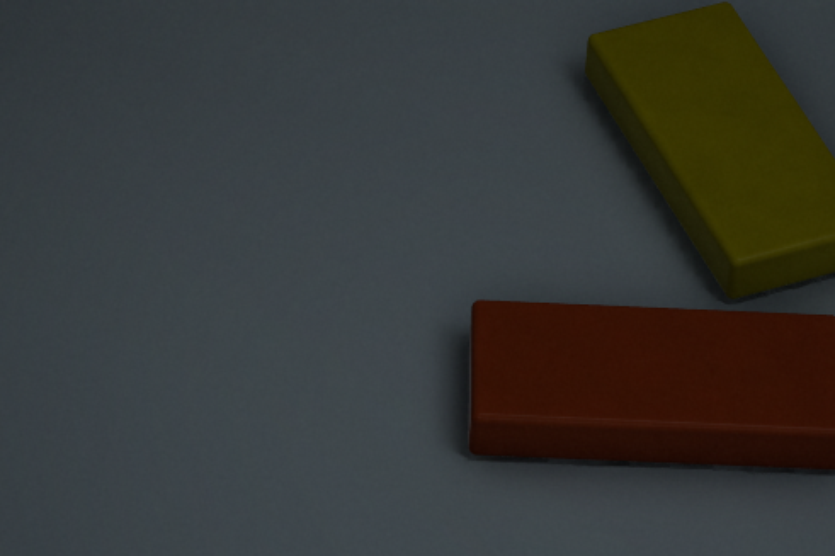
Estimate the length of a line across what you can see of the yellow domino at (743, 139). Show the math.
True size ≈ 2.1 cm
Edges: (661, 193), (798, 105)
Apparent size = sqrt((798 - 661)^2 + (193 - 105)^2) = 163 px
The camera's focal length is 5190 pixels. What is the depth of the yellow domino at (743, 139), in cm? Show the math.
Distance = focal length * true size / apparent size = 5190 * 2.1 / 163 = 66.9 cm
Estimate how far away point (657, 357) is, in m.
0.597
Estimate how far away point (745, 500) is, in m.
0.593
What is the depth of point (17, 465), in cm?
58.9
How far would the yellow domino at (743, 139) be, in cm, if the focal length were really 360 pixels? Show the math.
Distance = focal length * true size / apparent size = 360 * 2.1 / 163 = 4.6 cm
